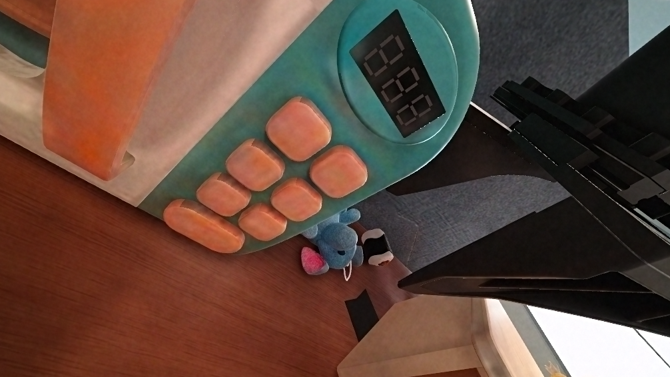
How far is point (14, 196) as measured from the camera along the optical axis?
7.7cm

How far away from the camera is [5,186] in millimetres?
77

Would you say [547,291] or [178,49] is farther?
[547,291]

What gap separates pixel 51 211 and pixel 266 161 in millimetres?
85

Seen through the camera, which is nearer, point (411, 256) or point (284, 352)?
point (284, 352)

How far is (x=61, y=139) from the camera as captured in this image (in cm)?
6.2

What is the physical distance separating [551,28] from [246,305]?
283mm

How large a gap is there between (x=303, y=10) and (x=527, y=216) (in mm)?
90

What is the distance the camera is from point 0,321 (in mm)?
64

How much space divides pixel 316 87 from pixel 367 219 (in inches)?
9.70

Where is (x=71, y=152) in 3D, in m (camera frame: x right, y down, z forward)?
(-0.078, -0.011, 0.065)

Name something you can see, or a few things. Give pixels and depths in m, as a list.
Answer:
- blue stuffed animal (325, 234): 0.174 m

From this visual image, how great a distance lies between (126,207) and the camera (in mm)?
101

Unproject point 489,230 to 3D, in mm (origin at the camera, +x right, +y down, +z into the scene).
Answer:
(212, 57, 297)

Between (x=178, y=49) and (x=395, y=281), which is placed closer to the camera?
(x=178, y=49)

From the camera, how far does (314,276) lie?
17.4 cm

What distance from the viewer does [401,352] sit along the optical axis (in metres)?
0.127

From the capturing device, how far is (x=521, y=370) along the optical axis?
11.5cm
